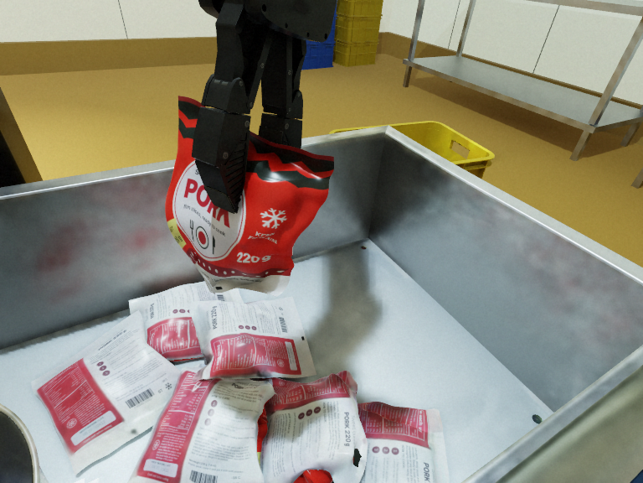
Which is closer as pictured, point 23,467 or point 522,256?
point 23,467

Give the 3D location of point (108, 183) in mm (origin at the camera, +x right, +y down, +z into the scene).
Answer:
(-265, -72, 454)

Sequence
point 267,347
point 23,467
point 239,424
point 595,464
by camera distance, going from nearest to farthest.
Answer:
point 595,464
point 23,467
point 239,424
point 267,347

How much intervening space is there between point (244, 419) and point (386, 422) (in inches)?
6.66

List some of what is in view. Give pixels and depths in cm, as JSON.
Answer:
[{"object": "packet", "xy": [244, 259], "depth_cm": 28.6}]

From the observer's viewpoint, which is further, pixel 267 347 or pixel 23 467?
pixel 267 347

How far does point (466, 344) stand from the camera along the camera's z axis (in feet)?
1.875

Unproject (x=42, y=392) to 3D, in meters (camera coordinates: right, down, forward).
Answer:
(-0.356, 0.192, 0.465)

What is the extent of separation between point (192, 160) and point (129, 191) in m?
0.224

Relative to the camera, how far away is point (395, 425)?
431 mm

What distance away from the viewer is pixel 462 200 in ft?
1.711

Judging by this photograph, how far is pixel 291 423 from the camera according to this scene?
429 millimetres

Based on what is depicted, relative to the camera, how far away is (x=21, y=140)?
74.3 cm

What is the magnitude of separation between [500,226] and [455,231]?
7.9cm

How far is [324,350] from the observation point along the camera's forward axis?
55.2 cm

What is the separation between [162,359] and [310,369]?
20.3cm

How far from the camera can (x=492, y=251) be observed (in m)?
0.502

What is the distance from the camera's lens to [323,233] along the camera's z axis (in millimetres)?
701
